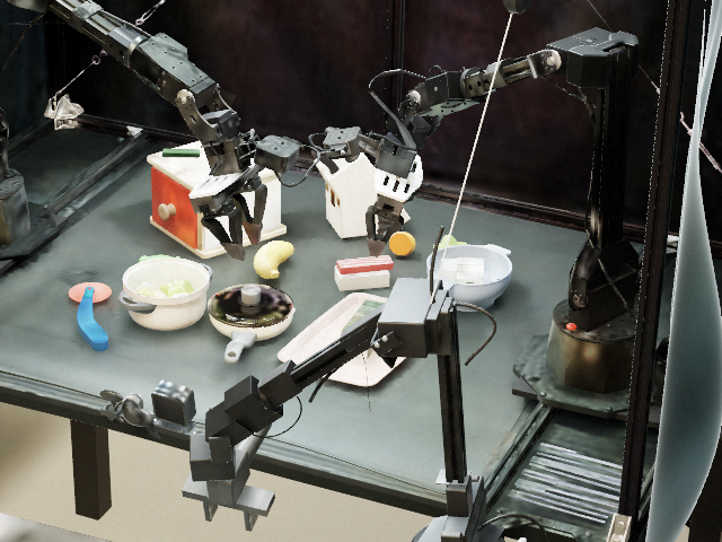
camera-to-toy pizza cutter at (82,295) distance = 8.8ft.
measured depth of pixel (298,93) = 9.9ft.
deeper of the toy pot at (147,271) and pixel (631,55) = The toy pot at (147,271).
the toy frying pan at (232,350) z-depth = 8.2ft.
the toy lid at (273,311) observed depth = 8.5ft.
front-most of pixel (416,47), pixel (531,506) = Pixel (531,506).
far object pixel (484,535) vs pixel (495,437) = Pixel (495,437).
